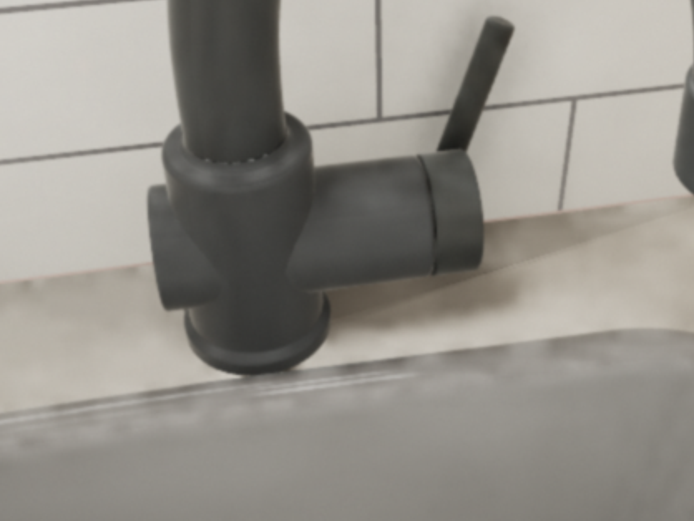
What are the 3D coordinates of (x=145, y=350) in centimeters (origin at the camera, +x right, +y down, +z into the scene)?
(-4.6, 2.0, 23.3)

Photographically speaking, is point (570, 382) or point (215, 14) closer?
point (215, 14)

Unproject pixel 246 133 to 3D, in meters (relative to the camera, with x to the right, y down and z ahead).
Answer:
(-0.019, -0.024, 0.193)

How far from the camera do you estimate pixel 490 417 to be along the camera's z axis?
22.2 cm

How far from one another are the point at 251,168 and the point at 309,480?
0.238 ft

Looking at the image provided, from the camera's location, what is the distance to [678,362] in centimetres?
21.9

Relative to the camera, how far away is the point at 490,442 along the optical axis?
0.744 ft

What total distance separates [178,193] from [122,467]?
0.195ft

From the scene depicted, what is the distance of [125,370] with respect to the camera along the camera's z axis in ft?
0.748

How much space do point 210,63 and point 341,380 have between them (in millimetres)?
73

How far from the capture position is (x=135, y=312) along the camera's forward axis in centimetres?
24.2

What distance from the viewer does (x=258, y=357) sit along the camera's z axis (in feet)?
0.732

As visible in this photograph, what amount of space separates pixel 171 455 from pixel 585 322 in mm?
97

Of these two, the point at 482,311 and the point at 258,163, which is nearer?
the point at 258,163

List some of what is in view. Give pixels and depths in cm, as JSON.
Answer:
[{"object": "dark grey tap", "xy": [460, 246], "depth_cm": 21.5}]

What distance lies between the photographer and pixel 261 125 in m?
0.194

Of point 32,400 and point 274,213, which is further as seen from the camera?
point 32,400

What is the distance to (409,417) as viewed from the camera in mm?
218
